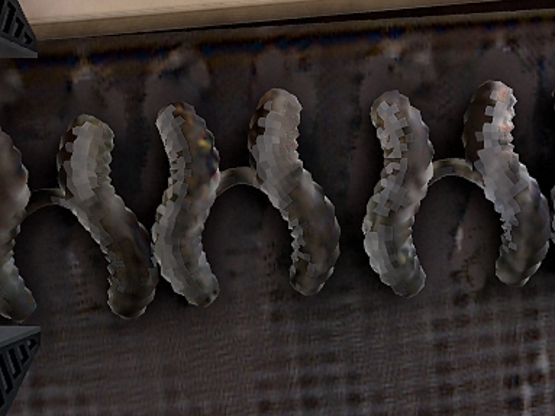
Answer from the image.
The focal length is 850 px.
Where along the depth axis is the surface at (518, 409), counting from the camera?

The camera is 23.1 cm from the surface at (518, 409).

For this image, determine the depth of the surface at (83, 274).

It's 24.1 cm away.

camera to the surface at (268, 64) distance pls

That's 23.6 cm.

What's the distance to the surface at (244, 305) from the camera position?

It's 23.7 cm away.

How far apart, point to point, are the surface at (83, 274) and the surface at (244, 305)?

About 4.5 cm apart.

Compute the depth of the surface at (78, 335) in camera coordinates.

Close to 24.1 cm.

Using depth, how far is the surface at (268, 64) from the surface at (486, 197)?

Straight line: 7.0 cm.

